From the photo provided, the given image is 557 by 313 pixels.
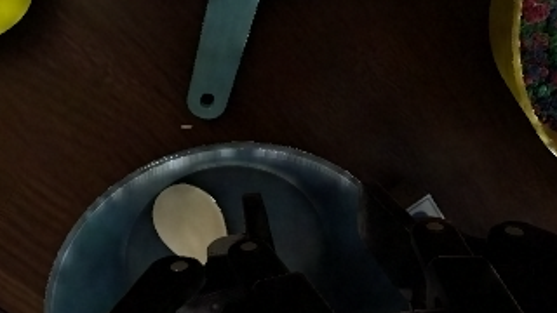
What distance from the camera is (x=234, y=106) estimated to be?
25.9 cm

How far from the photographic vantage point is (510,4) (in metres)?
0.213

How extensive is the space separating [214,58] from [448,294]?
172 millimetres

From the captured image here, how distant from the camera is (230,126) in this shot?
0.859 ft

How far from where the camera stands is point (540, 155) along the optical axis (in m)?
0.303

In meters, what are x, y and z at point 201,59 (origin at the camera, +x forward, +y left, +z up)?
(0.233, 0.039, 0.048)

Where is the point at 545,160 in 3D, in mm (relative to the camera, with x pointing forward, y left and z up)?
(305, -167, -3)

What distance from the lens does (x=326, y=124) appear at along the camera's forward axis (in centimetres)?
27.2

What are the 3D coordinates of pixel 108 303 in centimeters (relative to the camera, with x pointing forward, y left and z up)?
(25.1, 9.3, -8.0)

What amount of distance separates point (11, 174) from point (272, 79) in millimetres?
151

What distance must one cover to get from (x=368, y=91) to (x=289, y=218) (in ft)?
0.284

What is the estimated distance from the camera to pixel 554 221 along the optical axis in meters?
0.319

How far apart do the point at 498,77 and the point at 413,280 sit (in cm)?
19.5

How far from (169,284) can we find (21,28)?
7.28 inches

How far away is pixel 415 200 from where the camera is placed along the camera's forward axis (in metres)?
0.266

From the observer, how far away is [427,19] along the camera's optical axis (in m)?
0.266

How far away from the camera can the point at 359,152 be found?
280 millimetres
